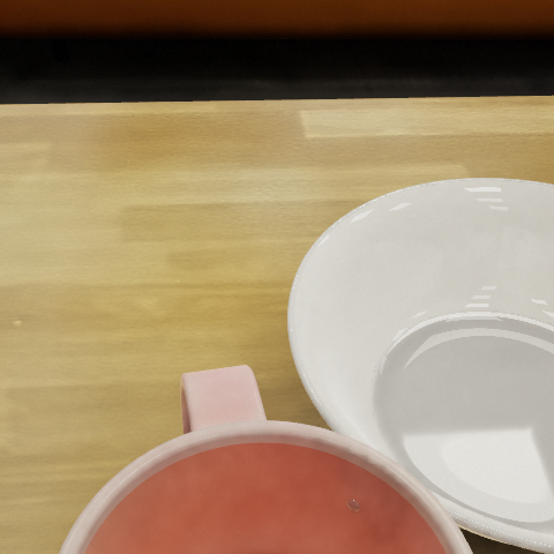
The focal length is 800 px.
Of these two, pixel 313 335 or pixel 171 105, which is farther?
pixel 171 105

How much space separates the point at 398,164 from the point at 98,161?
0.490ft

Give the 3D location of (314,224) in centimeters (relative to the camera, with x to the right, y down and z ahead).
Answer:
(1.7, -2.4, 36.7)

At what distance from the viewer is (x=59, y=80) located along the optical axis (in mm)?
1901

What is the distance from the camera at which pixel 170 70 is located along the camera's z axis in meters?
1.950

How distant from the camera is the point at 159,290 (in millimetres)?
330

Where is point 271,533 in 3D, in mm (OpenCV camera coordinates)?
(-1, 48, 150)

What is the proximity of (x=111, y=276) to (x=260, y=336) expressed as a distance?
7.1 cm

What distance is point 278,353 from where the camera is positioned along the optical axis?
12.08 inches

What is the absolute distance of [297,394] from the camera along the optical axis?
0.292 metres

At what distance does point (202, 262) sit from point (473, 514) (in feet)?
0.574

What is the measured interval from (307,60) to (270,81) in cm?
14.1

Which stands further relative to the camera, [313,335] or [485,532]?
[313,335]

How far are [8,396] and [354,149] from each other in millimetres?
216

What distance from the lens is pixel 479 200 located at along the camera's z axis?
31.0cm

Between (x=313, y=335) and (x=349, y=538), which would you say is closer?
(x=349, y=538)

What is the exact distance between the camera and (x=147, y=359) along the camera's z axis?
0.302 meters

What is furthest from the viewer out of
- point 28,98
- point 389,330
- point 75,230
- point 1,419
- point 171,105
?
point 28,98

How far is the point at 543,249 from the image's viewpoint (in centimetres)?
31.2

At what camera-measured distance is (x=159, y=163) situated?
0.398 metres

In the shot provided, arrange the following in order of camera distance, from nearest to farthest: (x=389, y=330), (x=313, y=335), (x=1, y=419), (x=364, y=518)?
1. (x=364, y=518)
2. (x=313, y=335)
3. (x=1, y=419)
4. (x=389, y=330)

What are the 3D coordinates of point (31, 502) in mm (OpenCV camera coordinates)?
(-79, 73, 254)

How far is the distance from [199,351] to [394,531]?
0.591ft
